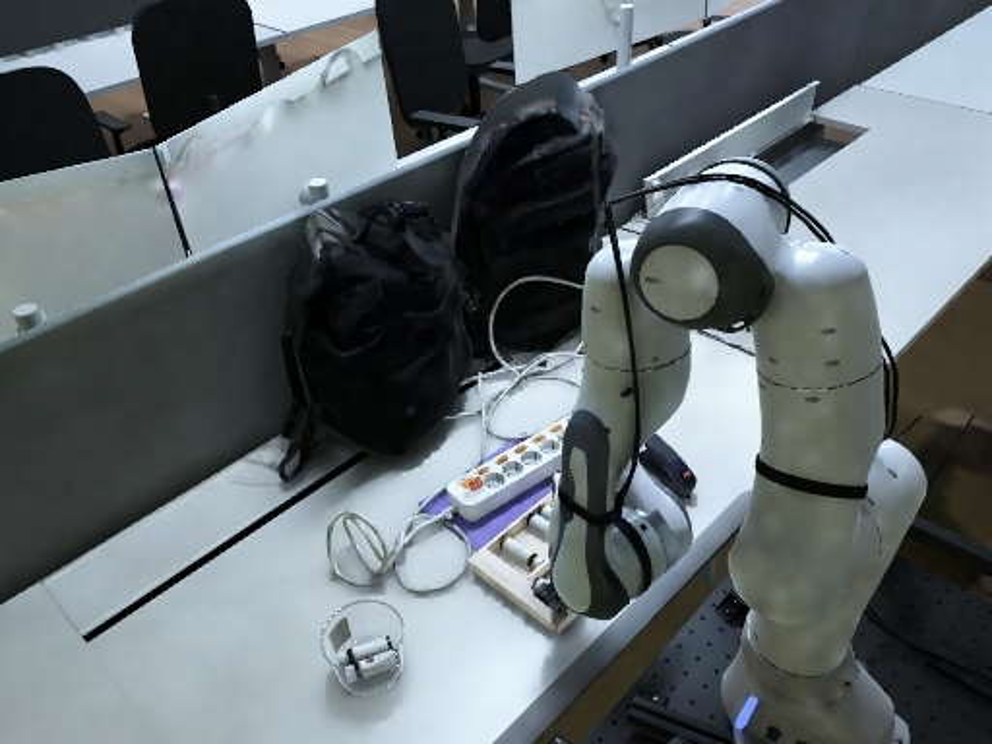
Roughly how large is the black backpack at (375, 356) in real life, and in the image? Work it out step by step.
Real size ~ 44.9 cm
Edges: (374, 455), (378, 203)
Size in the image = sqrt((378 - 374)**2 + (455 - 203)**2) = 252 px
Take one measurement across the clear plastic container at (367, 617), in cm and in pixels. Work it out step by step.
Real size ~ 12.6 cm
Edges: (362, 600), (362, 693)
Size in the image = 693 - 600 = 93 px
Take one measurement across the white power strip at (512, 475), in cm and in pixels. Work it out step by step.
Real size ~ 7.9 cm
Edges: (500, 453), (522, 491)
Size in the image = sqrt((522 - 500)**2 + (491 - 453)**2) = 44 px
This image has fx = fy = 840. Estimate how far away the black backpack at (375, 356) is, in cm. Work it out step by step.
Distance = focal length * real size / size in the image = 840 * 44.9 / 252 = 149.7 cm
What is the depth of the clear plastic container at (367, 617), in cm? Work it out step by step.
Distance = focal length * real size / size in the image = 840 * 12.6 / 93 = 113.8 cm
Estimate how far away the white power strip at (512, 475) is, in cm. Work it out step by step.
Distance = focal length * real size / size in the image = 840 * 7.9 / 44 = 150.8 cm
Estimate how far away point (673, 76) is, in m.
2.114
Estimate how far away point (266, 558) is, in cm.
138.3
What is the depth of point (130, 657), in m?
1.247
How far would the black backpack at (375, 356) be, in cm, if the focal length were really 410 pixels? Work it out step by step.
Distance = focal length * real size / size in the image = 410 * 44.9 / 252 = 73.1 cm
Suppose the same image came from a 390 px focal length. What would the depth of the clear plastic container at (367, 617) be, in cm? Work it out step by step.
Distance = focal length * real size / size in the image = 390 * 12.6 / 93 = 52.8 cm
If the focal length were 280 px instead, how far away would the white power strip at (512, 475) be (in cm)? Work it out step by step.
Distance = focal length * real size / size in the image = 280 * 7.9 / 44 = 50.3 cm
